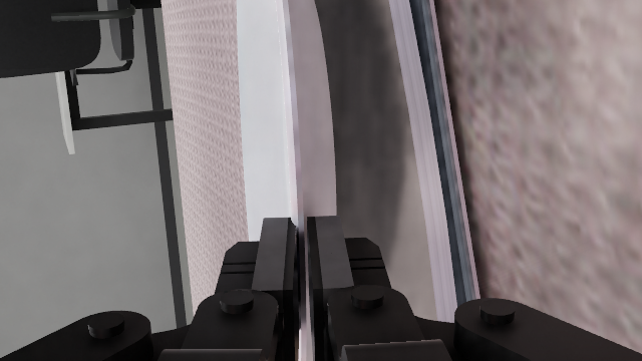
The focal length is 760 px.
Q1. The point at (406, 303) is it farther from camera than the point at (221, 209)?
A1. No

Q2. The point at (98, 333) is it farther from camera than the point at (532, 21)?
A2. No

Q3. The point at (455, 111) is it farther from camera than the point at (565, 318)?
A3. Yes

